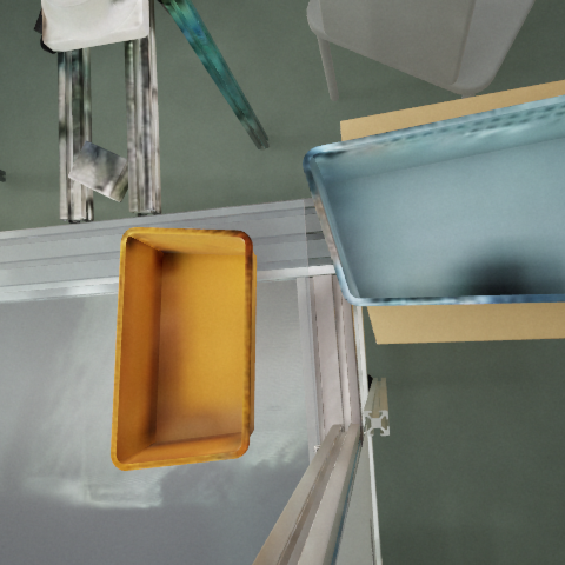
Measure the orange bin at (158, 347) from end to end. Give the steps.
Real span ≈ 23.6 cm
Edge pixels: (181, 464), (188, 228)
Span in the image = √((188 - 181)² + (464 - 228)²) = 236 px
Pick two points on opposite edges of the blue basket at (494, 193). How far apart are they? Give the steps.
Real span ≈ 16.7 cm
Edge pixels: (475, 113), (479, 303)
Span in the image = √((479 - 475)² + (303 - 113)²) = 190 px
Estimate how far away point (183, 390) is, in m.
0.638
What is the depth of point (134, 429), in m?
0.595
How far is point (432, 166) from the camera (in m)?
0.573
